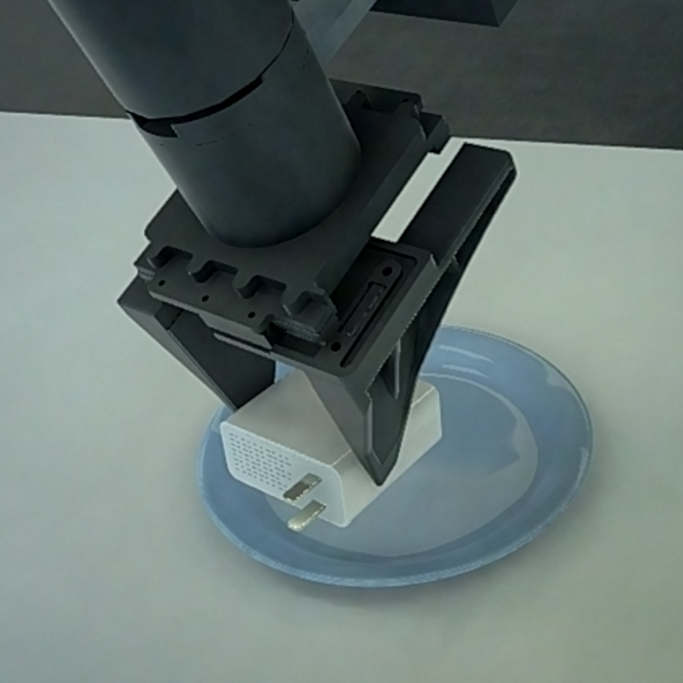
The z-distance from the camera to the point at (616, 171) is 69.1 cm.
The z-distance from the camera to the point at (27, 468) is 52.4 cm.
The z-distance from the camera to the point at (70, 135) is 86.0 cm.
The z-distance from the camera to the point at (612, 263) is 60.4 cm.
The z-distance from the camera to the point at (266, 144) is 30.8 cm.
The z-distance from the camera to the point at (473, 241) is 36.1 cm.
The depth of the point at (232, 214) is 32.8 cm.
